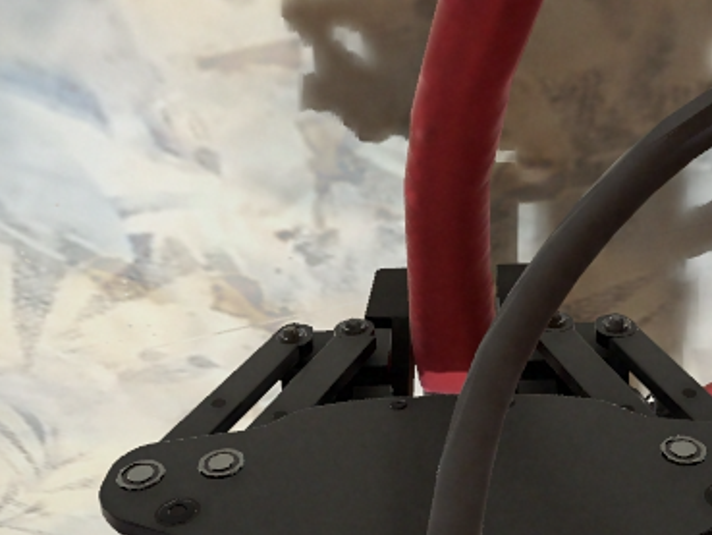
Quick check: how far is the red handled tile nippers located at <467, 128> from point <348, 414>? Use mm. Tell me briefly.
approx 43 mm
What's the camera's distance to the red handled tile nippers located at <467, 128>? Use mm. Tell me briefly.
Depth: 138 mm.
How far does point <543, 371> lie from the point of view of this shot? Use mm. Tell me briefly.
Around 164 mm.
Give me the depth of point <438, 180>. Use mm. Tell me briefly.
Somewhere near 146 mm.
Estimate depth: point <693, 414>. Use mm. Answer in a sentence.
The depth is 140 mm.
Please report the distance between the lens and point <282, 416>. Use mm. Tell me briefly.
148 mm or so.
